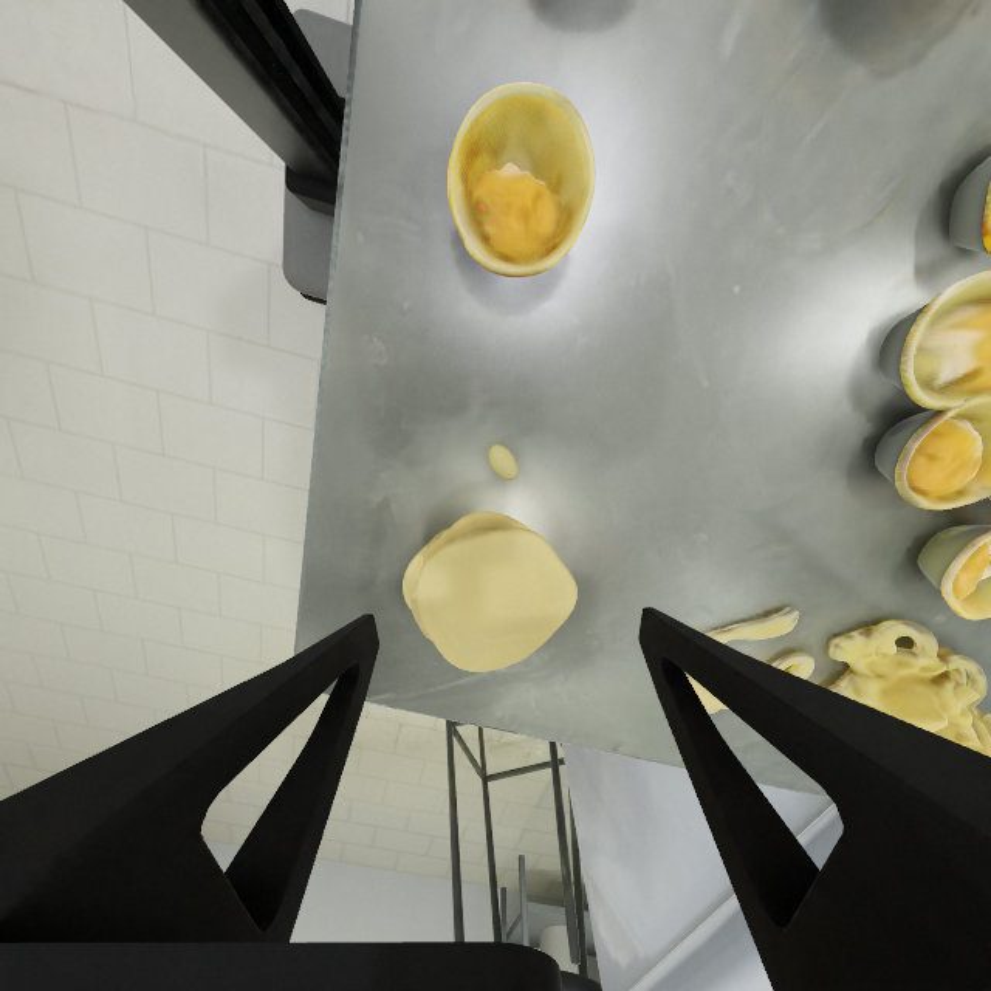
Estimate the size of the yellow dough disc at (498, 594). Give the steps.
Physical size ≈ 7.6 cm
Opposite edges: (425, 631), (563, 562)
Apparent size = sqrt((563 - 425)^2 + (631 - 562)^2) = 154 px
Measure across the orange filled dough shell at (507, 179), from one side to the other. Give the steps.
Physical size ≈ 5.0 cm
Opposite edges: (447, 179), (594, 179)
Apparent size = 594 - 447 = 147 px
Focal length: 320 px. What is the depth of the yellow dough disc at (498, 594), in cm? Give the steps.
Depth = focal length * physical size / apparent size = 320 * 7.6 / 154 = 15.8 cm
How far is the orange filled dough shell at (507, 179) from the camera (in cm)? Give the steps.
Depth = focal length * physical size / apparent size = 320 * 5.0 / 147 = 10.9 cm
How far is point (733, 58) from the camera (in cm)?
11.4
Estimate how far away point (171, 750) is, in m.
0.048
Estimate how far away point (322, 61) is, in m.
0.607
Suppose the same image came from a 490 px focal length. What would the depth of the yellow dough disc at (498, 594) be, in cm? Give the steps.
Depth = focal length * physical size / apparent size = 490 * 7.6 / 154 = 24.2 cm
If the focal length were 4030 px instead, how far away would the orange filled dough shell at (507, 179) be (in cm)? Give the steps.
Depth = focal length * physical size / apparent size = 4030 * 5.0 / 147 = 137.1 cm
